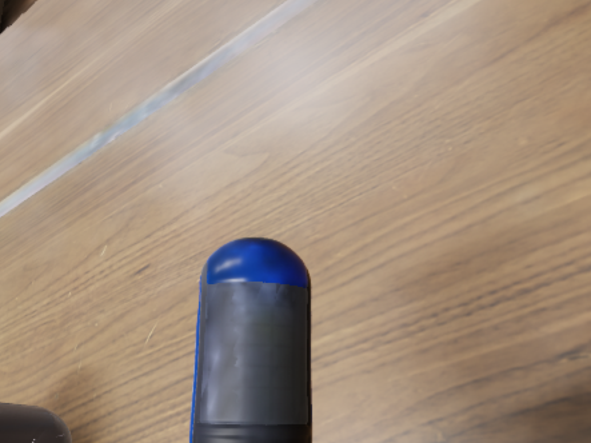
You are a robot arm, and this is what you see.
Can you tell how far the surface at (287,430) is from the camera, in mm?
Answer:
138
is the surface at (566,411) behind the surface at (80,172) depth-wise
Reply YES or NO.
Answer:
NO.
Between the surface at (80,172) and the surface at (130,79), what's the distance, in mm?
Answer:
89
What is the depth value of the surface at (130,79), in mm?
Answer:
453
